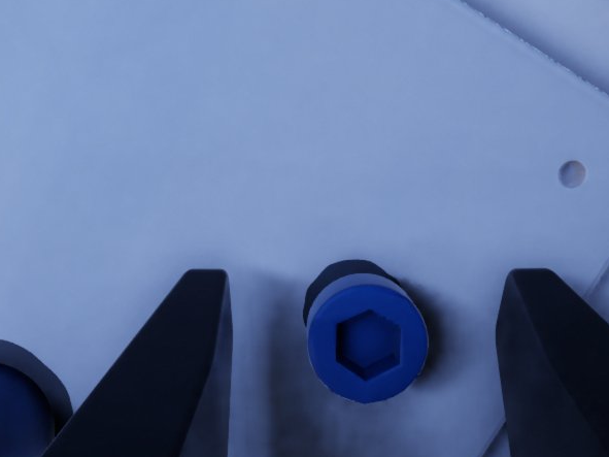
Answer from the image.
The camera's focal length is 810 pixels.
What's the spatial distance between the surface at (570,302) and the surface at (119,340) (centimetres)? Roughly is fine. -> About 6 centimeters
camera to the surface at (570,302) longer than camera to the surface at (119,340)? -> No
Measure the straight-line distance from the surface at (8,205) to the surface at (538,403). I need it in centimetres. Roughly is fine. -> About 7 centimeters
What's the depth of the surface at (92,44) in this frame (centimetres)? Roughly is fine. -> About 10 centimeters
